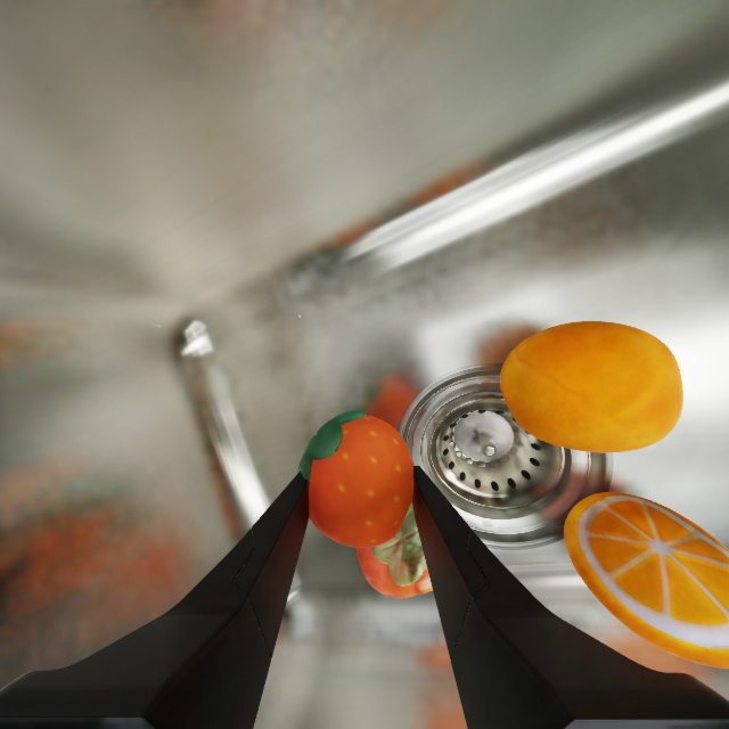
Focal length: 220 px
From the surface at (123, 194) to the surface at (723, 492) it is 29.8 centimetres.
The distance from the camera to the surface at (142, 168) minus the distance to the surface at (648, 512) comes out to -3.3 centimetres.
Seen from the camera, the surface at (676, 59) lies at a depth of 9.0 centimetres.
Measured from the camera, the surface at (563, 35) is 7.2 centimetres away.
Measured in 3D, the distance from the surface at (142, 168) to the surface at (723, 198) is 23.9 centimetres.
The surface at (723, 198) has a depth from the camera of 10.3 centimetres.
